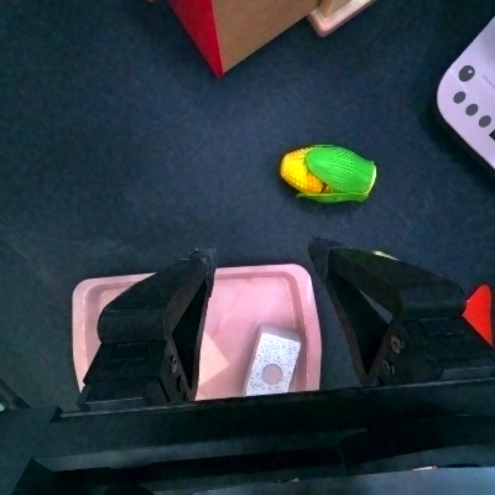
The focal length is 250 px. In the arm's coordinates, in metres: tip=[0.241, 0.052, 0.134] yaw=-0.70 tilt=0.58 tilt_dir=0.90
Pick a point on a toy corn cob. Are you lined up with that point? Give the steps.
Toy corn cob: at (357, 173)
Spot straight below the gripper: (256, 241)
Gap right in the picture ≈ 0.080 m
Gap up in the picture ≈ 0.049 m
Picture right, in the arm's axes = (cos(yaw), sin(yaw)) = (cos(-0.70), sin(-0.70)) = (0.765, -0.644)
Picture up, in the arm's axes = (-sin(yaw), cos(yaw)) = (0.644, 0.765)
Move = gap right × picture right + gap up × picture up = 0.080 × (0.765, -0.644) + 0.049 × (0.644, 0.765) = (0.093, -0.014) m
Target = tip + move = (0.241, 0.052) + (0.093, -0.014) = (0.334, 0.038) m
Length of the move = √(0.093² + (-0.014)²) = 0.094 m
Lined up (within 0.02 m)? 0.094 ≥ 0.02, so no
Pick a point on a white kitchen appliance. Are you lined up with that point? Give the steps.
White kitchen appliance: at (477, 111)
Spot straight below the gripper: (256, 241)
Gap right in the picture ≈ 0.188 m
Gap up in the picture ≈ 0.098 m
Picture right, in the arm's axes = (cos(yaw), sin(yaw)) = (cos(-0.70), sin(-0.70)) = (0.765, -0.644)
Picture up, in the arm's axes = (-sin(yaw), cos(yaw)) = (0.644, 0.765)
Move = gap right × picture right + gap up × picture up = 0.188 × (0.765, -0.644) + 0.098 × (0.644, 0.765) = (0.207, -0.046) m
Target = tip + move = (0.241, 0.052) + (0.207, -0.046) = (0.448, 0.006) m
Length of the move = √(0.207² + (-0.046)²) = 0.212 m
Lined up (within 0.02 m)? 0.212 ≥ 0.02, so no
